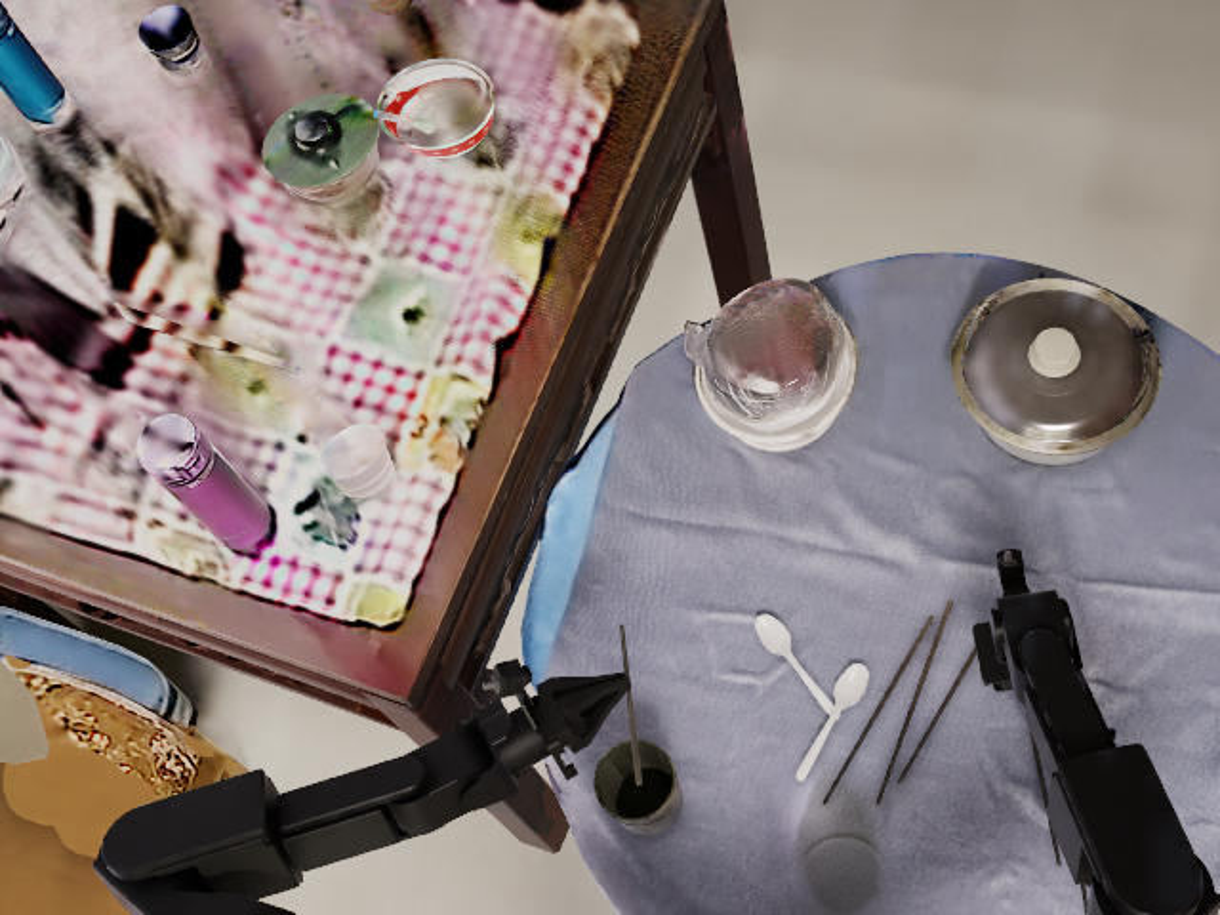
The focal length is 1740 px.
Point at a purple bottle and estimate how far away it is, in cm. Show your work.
Location: (172, 435)
Edges: (181, 504), (226, 459)
Apparent span = √((226 - 181)² + (504 - 459)²) = 64 px
Physical span ≈ 6.6 cm
Distance from the camera = focal length · physical span / apparent span = 1740 · 6.6 / 64 = 179.4 cm
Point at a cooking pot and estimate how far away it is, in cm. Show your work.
Location: (994, 431)
Edges: (974, 421), (1137, 312)
Apparent span = √((1137 - 974)² + (421 - 312)²) = 196 px
Physical span ≈ 22.8 cm
Distance from the camera = focal length · physical span / apparent span = 1740 · 22.8 / 196 = 202.4 cm
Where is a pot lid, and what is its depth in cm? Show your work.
Location: (1058, 365)
Edges: (964, 366), (1143, 366)
Apparent span = 1143 - 964 = 179 px
Physical span ≈ 19.7 cm
Distance from the camera = focal length · physical span / apparent span = 1740 · 19.7 / 179 = 191.5 cm
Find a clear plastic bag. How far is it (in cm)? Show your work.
Location: (755, 332)
Edges: (707, 390), (839, 320)
Apparent span = √((839 - 707)² + (390 - 320)²) = 149 px
Physical span ≈ 17.4 cm
Distance from the camera = focal length · physical span / apparent span = 1740 · 17.4 / 149 = 203.2 cm
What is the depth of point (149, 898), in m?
1.64
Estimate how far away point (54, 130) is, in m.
2.24
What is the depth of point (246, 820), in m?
1.66
